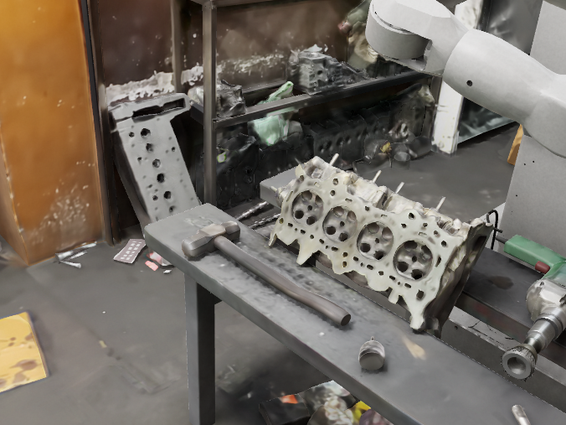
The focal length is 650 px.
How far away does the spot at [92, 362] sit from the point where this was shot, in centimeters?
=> 170
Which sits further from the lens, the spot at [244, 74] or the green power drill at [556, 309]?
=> spot at [244, 74]
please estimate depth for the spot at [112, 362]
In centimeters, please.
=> 169
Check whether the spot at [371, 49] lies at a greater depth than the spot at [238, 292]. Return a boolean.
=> true
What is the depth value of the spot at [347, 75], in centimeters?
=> 245
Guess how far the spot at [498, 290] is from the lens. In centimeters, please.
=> 117
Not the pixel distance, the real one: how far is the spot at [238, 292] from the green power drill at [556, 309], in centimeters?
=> 53
